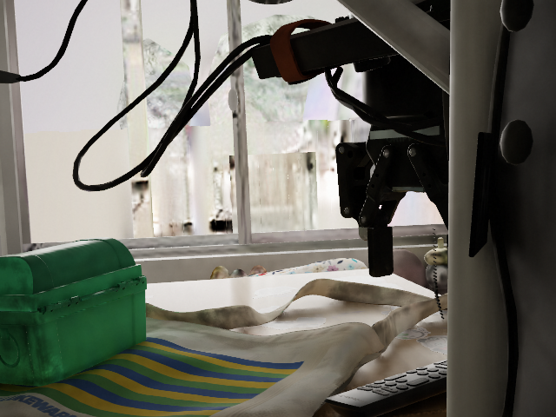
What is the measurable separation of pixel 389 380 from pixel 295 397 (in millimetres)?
72

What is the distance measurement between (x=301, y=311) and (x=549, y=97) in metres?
0.671

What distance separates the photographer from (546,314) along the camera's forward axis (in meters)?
0.153

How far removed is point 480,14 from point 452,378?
0.382 ft

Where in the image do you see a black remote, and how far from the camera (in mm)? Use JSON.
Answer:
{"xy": [424, 383], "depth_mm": 489}

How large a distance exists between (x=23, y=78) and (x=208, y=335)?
30.1 centimetres

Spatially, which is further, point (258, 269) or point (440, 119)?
point (258, 269)

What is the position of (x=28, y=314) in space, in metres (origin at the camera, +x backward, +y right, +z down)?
(-0.521, -0.190, 0.081)

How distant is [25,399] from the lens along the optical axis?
493 millimetres

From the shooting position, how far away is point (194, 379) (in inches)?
21.93

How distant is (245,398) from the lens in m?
0.502

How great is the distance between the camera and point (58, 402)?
1.621ft

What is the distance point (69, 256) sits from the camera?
1.873ft

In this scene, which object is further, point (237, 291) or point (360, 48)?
point (237, 291)

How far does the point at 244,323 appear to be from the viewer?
2.407ft

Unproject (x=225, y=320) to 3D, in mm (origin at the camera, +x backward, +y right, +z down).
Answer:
(-724, -56, 118)

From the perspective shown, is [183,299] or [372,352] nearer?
[372,352]

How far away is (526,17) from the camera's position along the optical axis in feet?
0.467
